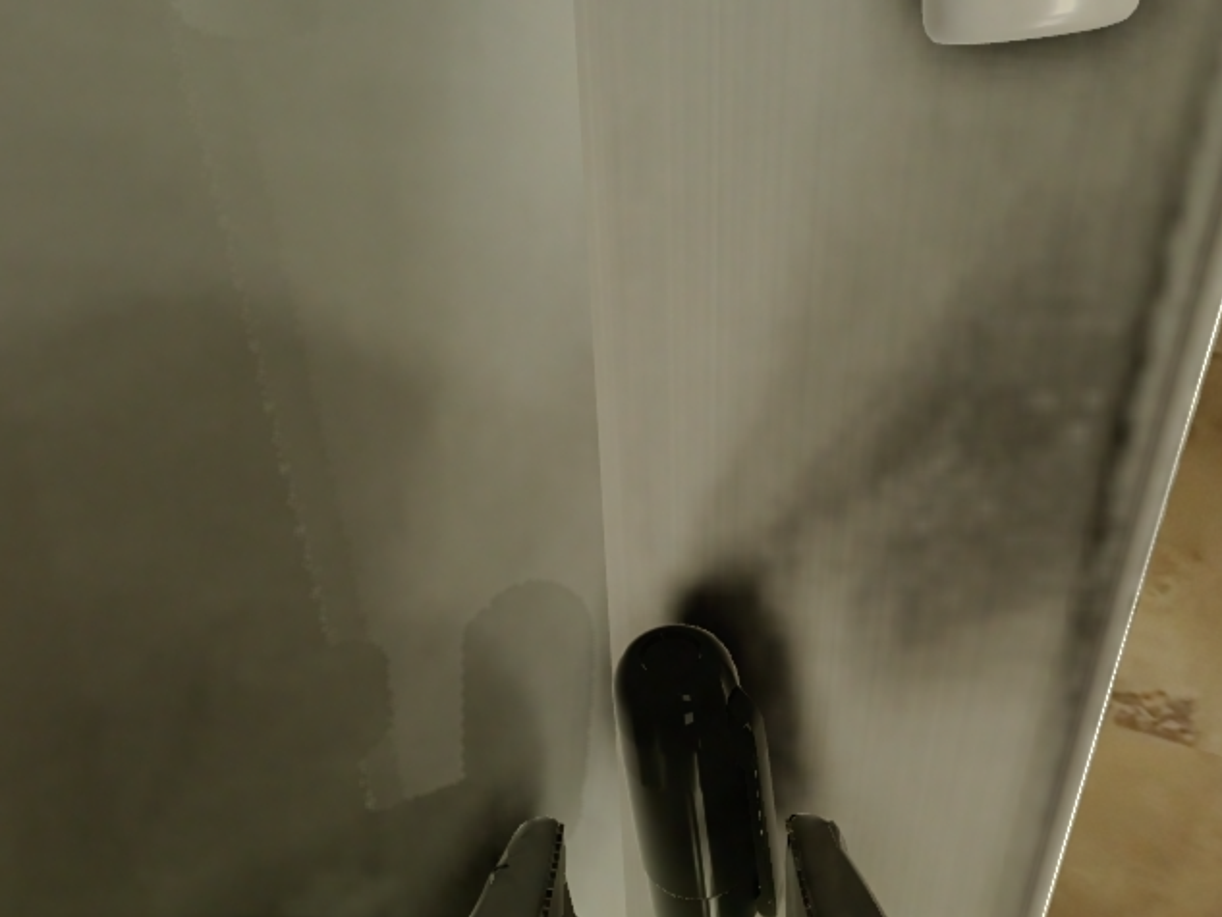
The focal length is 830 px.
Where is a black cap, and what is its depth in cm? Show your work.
Location: (690, 846)
Opposite edges: (627, 787), (769, 765)
Apparent size = √((769 − 627)² + (787 − 765)²) = 144 px
True size ≈ 1.8 cm
Distance from the camera = focal length × true size / apparent size = 830 × 1.8 / 144 = 10.4 cm
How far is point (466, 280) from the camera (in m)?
0.067
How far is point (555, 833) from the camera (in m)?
0.085
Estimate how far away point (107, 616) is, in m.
0.044
